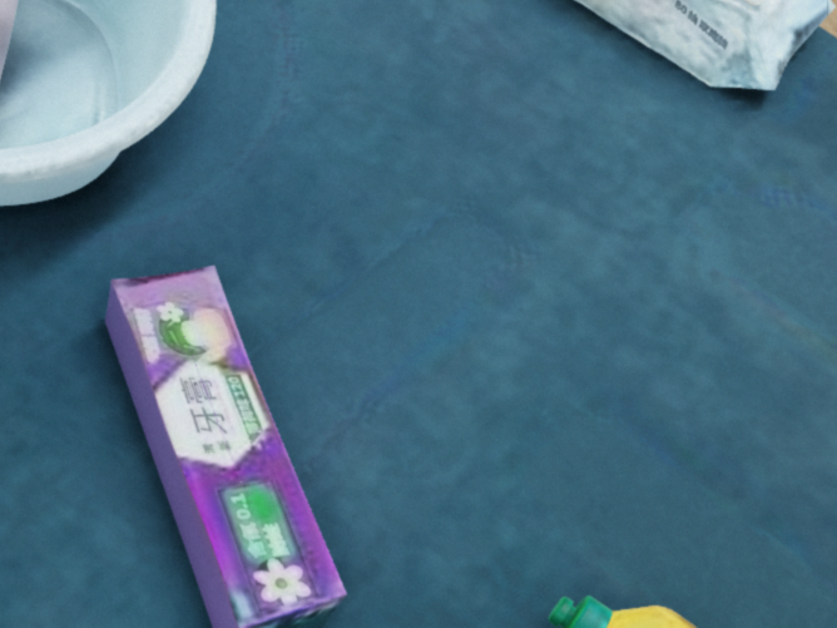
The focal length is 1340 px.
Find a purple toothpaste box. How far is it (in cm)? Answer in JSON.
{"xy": [256, 557], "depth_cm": 60.6}
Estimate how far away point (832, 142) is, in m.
0.866
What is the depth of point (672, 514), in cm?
69.6
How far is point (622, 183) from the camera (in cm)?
81.8
